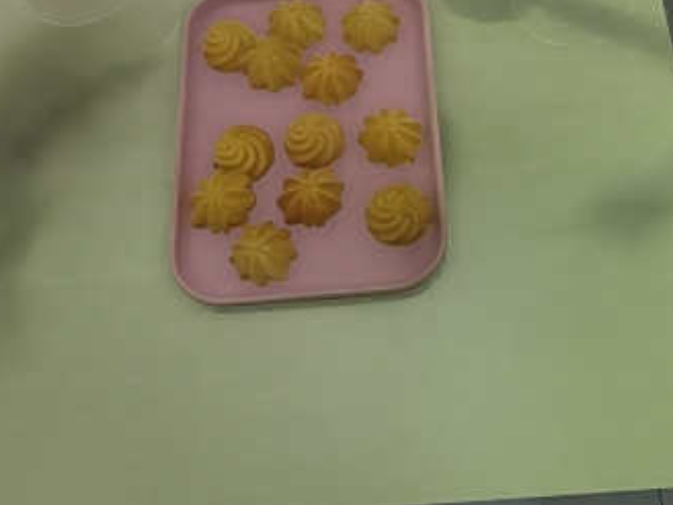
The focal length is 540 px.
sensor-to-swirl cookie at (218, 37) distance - 39 cm
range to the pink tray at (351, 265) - 34 cm
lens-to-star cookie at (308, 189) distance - 34 cm
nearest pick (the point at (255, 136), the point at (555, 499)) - The point at (255, 136)
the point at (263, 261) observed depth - 33 cm
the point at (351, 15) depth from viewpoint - 38 cm
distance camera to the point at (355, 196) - 35 cm
